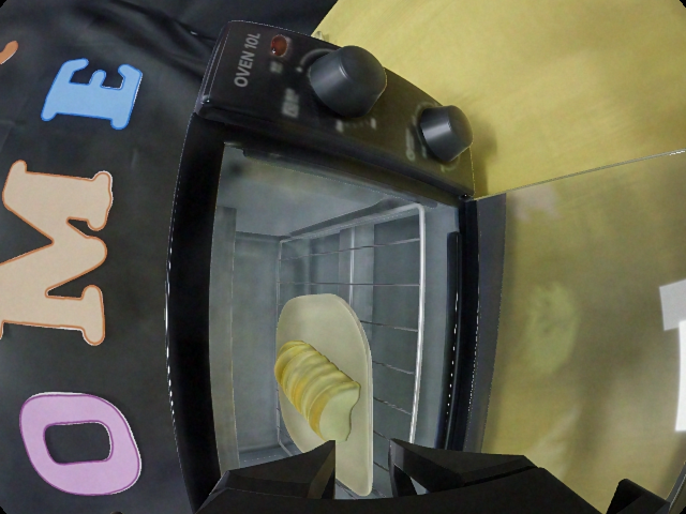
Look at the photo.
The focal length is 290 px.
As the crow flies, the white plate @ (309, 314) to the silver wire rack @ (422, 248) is 5 inches.
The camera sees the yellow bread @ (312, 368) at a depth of 8 inches.
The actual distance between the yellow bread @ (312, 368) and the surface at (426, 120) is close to 7 inches.
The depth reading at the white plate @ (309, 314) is 10 inches.
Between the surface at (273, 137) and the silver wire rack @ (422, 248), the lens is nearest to the surface at (273, 137).
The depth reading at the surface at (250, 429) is 12 inches.
